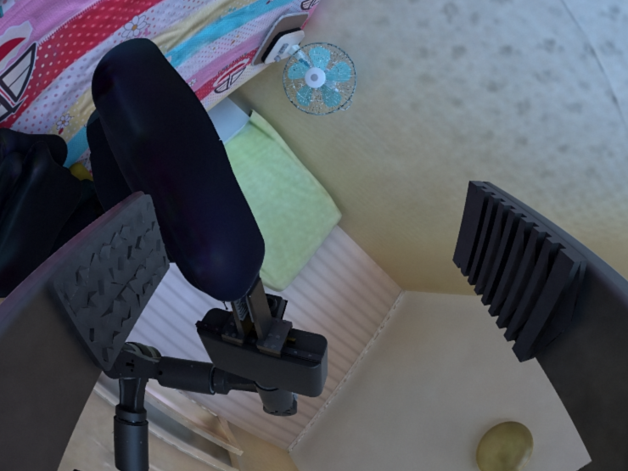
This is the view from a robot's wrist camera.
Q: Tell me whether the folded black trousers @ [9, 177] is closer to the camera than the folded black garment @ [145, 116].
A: nope
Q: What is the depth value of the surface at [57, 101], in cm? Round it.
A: 36
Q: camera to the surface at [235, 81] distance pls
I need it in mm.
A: 1086
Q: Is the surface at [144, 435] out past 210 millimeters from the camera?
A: yep
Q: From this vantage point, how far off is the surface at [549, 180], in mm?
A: 982
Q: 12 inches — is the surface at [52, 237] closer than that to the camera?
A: nope
